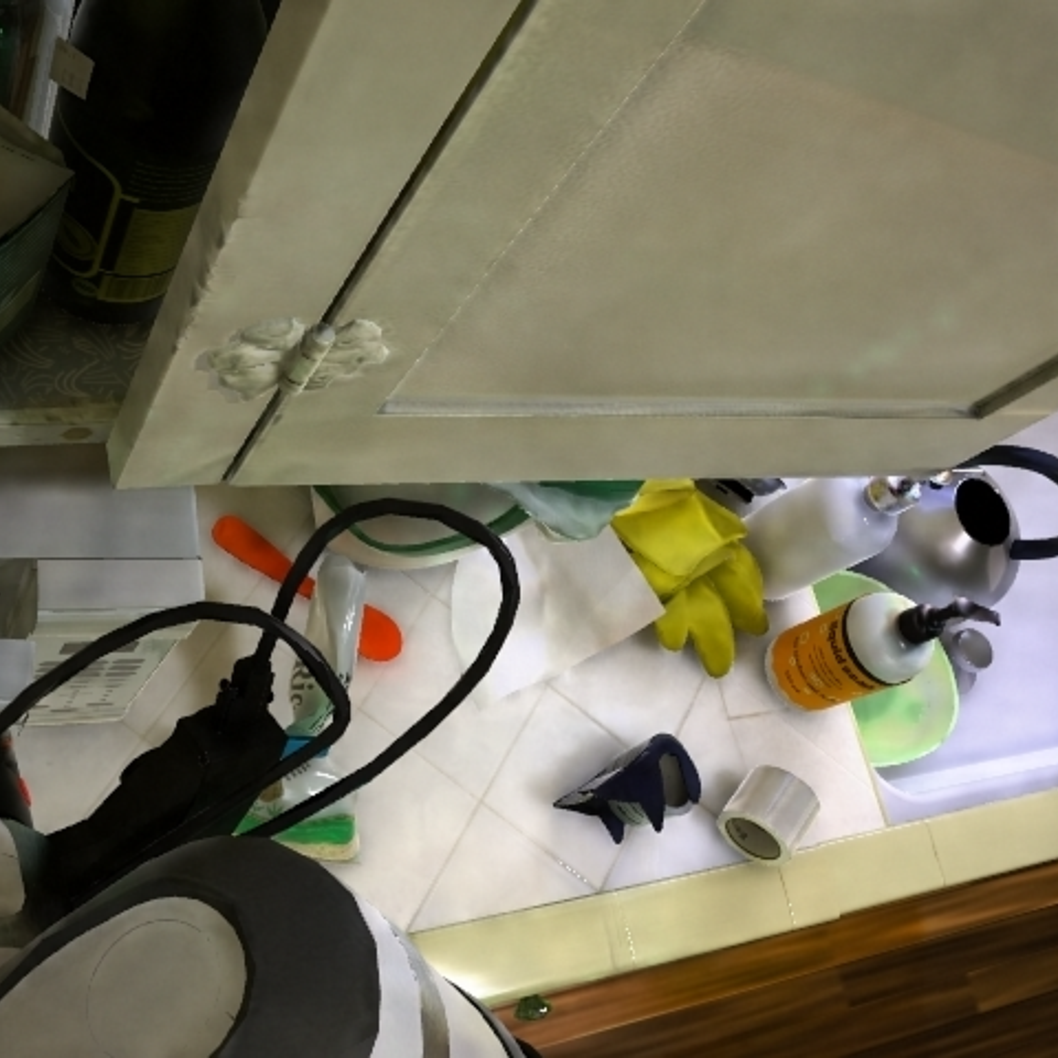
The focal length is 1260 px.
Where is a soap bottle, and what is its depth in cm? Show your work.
Location: (794, 660)
Edge pixels: (828, 610), (866, 693)
Span in the image = sqrt((866 - 828)^2 + (693 - 610)^2) = 91 px
Physical span: about 6.7 cm
Distance from the camera = focal length * physical span / span in the image = 1260 * 6.7 / 91 = 92.8 cm
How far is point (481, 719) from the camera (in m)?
0.915
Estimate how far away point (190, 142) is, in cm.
40.9
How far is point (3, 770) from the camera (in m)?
0.406
